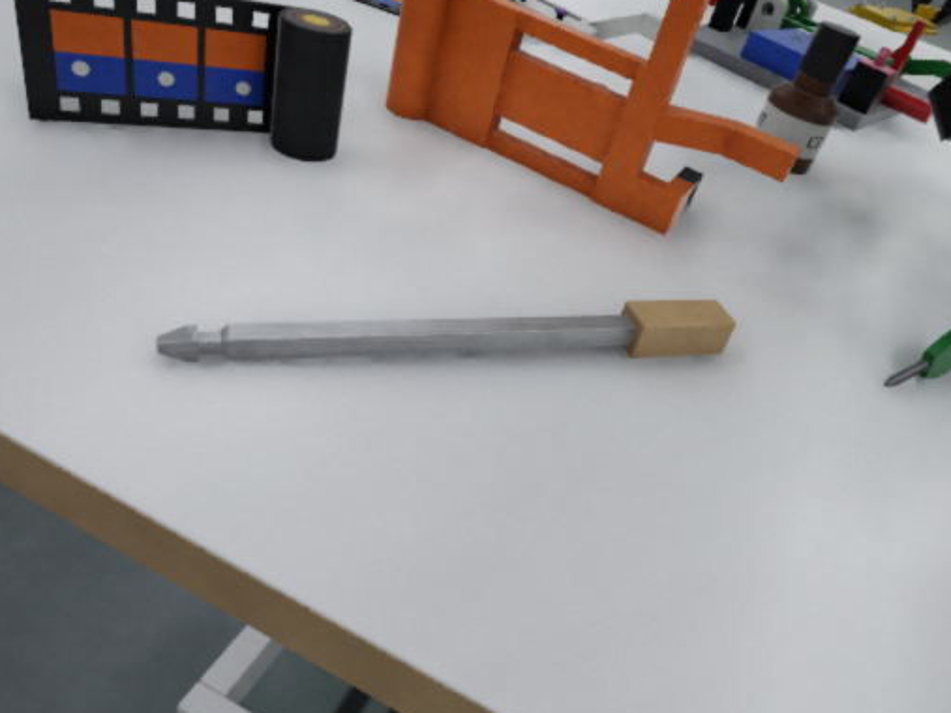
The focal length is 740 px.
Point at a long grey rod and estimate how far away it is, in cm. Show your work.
Location: (634, 329)
Endpoints: (165, 333), (733, 328)
Apparent size = sqrt((733 - 165)^2 + (333 - 328)^2) = 568 px
True size: about 16.5 cm
Depth = focal length * true size / apparent size = 740 * 16.5 / 568 = 21.5 cm
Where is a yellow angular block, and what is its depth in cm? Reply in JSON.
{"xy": [860, 10], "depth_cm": 72.8}
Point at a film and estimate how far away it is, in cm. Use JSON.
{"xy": [293, 109], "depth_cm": 26.7}
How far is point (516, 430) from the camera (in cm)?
19.7
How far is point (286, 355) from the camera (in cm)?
19.1
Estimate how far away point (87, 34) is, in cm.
24.1
